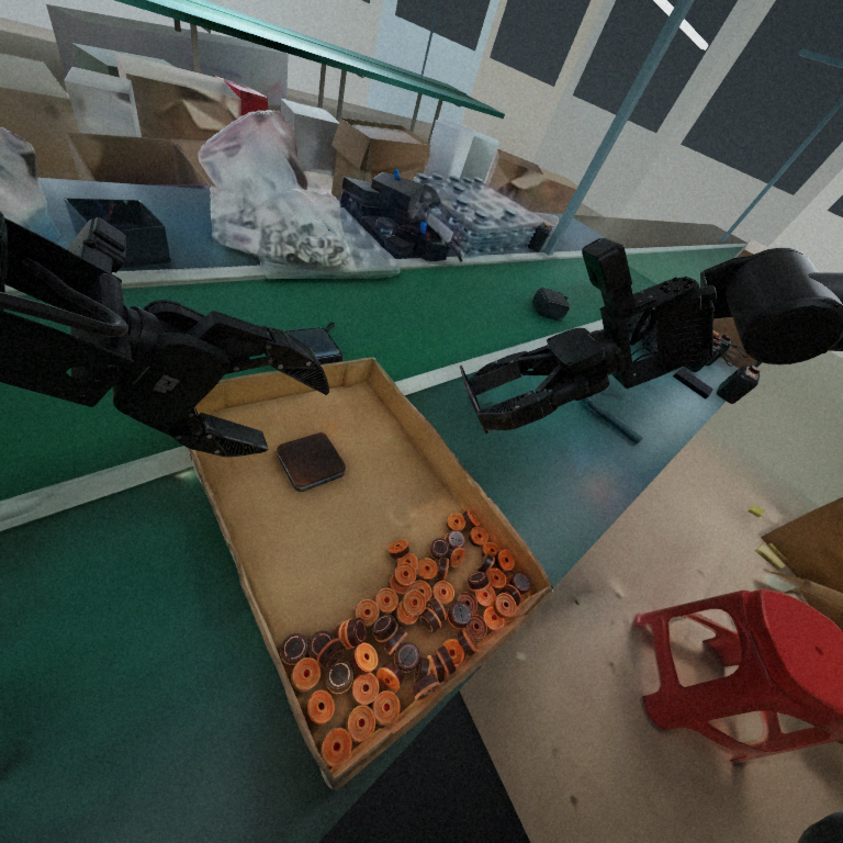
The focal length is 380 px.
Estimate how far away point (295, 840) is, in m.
0.303
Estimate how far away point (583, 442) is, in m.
0.767
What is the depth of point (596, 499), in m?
0.668
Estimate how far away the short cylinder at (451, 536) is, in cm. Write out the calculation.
Physical span ≈ 8.5 cm
Edges: (436, 559), (470, 510)
Span in pixels = √((470 - 436)² + (559 - 510)²) = 60 px
Distance from the camera = focal length × physical span / span in pixels = 380 × 8.5 / 60 = 53.8 cm
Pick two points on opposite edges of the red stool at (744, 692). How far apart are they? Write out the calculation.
Physical span ≈ 48.0 cm
Edges: (734, 591), (752, 759)
Span in pixels = √((752 - 734)² + (759 - 591)²) = 169 px
